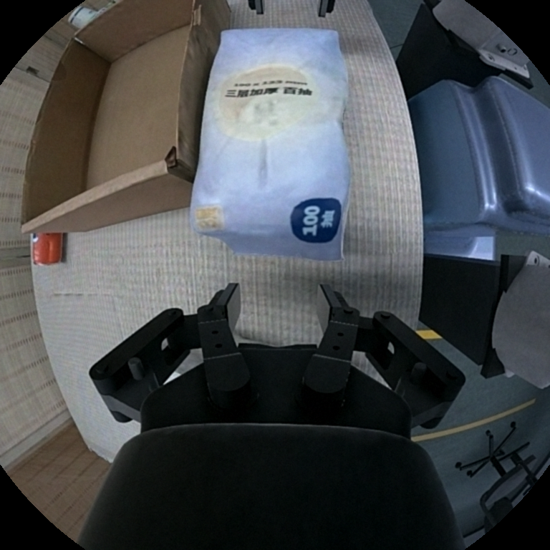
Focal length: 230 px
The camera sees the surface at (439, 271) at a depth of 13.8 inches.
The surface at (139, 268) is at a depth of 10.2 inches.
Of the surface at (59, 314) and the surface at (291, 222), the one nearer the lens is the surface at (291, 222).
